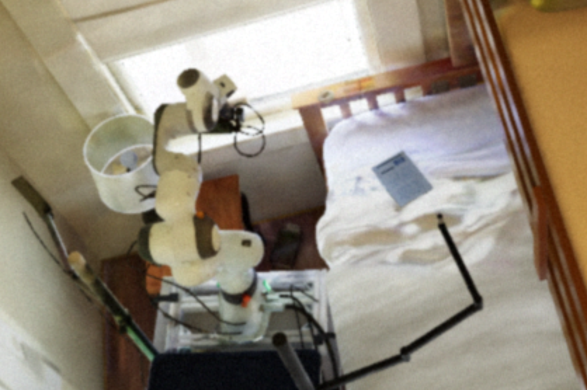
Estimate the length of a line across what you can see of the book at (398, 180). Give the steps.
Real size ~ 13.1 cm
Opposite edges: (386, 190), (417, 167)
Size in pixels = sqrt((417 - 386)**2 + (190 - 167)**2) = 39 px
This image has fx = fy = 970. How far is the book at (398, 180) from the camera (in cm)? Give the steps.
Depth = focal length * real size / size in pixels = 970 * 13.1 / 39 = 325.8 cm
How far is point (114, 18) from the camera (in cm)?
296.0
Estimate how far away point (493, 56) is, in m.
2.402
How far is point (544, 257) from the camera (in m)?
2.179
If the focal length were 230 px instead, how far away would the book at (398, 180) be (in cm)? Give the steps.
Depth = focal length * real size / size in pixels = 230 * 13.1 / 39 = 77.3 cm
